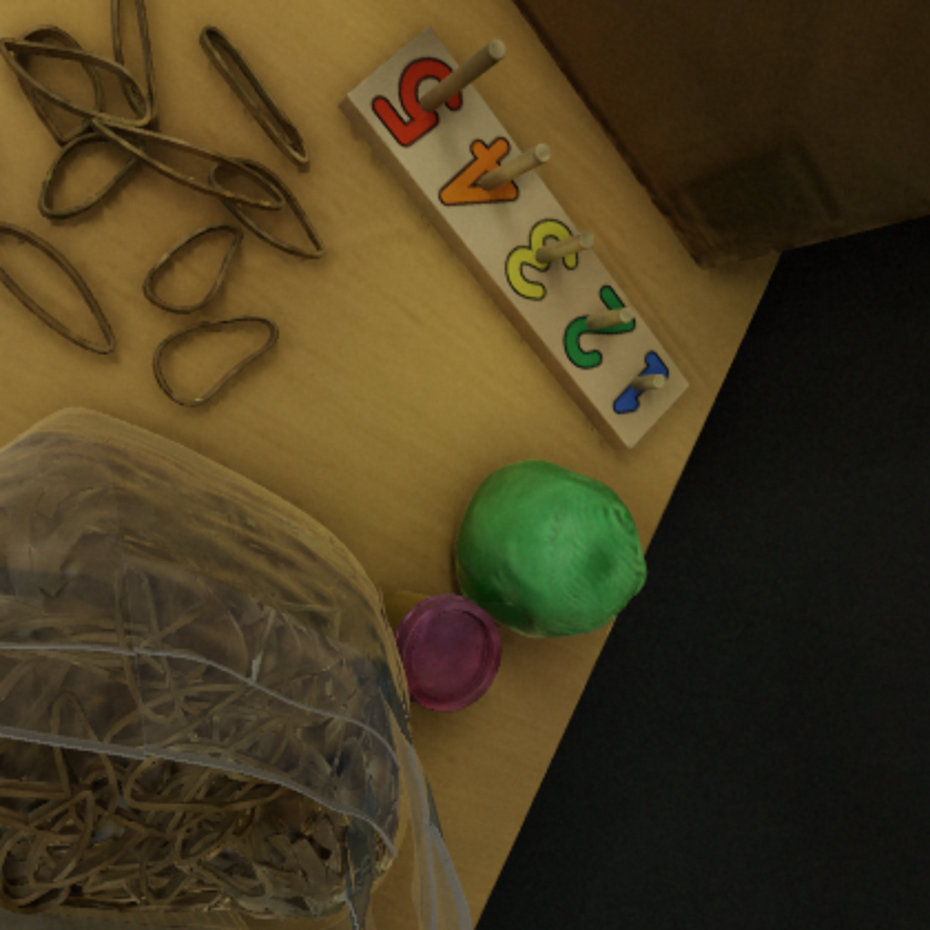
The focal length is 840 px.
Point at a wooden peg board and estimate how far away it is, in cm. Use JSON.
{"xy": [574, 337], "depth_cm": 39.6}
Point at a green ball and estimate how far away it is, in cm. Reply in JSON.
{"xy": [581, 554], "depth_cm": 34.3}
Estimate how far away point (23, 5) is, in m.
0.298
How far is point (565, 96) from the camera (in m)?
0.393
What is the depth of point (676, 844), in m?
0.402
